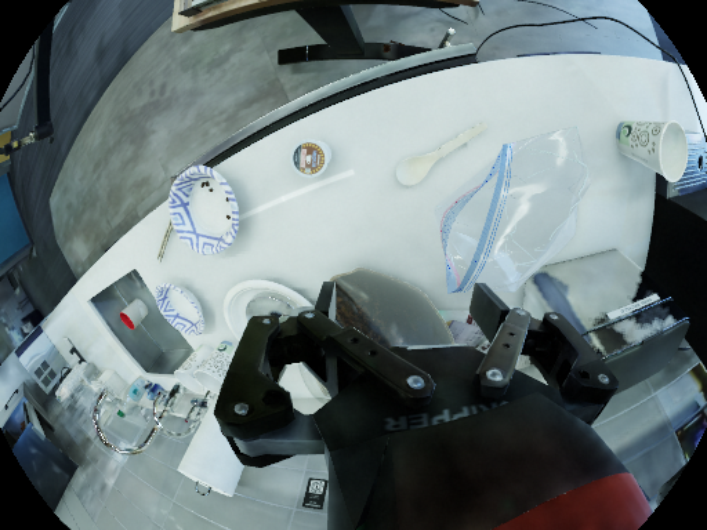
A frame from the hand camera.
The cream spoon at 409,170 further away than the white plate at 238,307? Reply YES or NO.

NO.

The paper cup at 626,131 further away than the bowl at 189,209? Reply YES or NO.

NO.

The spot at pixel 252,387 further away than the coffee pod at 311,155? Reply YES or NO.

NO.

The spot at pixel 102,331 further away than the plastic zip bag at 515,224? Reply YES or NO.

YES.

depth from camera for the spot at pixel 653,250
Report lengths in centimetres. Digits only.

29.4

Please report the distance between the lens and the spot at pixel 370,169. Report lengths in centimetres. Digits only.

35.2

